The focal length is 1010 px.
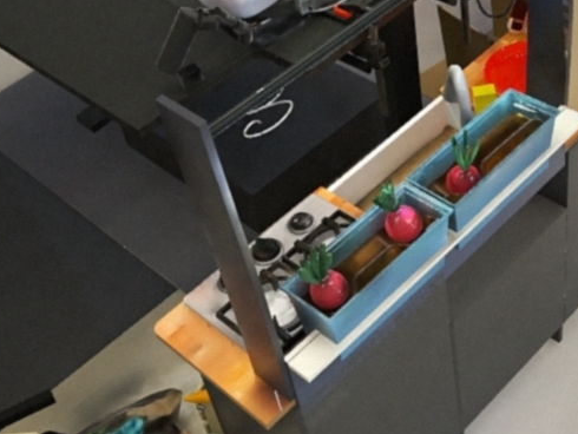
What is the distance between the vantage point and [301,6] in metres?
1.910

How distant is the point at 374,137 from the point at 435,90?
272 mm

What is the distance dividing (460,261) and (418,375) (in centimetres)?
22.1

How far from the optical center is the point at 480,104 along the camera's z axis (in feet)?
6.048

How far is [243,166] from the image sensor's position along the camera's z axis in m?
2.492

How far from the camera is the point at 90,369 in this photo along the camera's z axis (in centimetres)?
232.2

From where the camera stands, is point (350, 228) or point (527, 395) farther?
point (527, 395)

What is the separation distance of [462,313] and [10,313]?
121.6 cm

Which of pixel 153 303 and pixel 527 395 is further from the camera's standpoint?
pixel 153 303

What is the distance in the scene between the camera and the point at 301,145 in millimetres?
2513

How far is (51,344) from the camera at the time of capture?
2388 mm

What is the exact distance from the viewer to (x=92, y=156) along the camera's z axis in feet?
9.328

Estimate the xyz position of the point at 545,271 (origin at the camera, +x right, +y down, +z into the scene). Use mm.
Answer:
(492, 105, 1932)

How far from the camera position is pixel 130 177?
9.040 ft

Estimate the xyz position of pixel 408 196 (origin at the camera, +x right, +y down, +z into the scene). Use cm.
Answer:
(18.2, -3.1, 153.0)

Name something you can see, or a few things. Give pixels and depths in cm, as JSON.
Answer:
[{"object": "red radish", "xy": [335, 293], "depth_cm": 141.8}, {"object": "toy radish", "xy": [404, 218], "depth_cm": 147.8}, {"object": "grey tap", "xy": [451, 93], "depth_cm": 168.9}]

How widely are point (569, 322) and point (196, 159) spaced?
1292 mm

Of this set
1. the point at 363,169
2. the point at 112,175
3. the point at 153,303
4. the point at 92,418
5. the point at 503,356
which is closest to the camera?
the point at 363,169
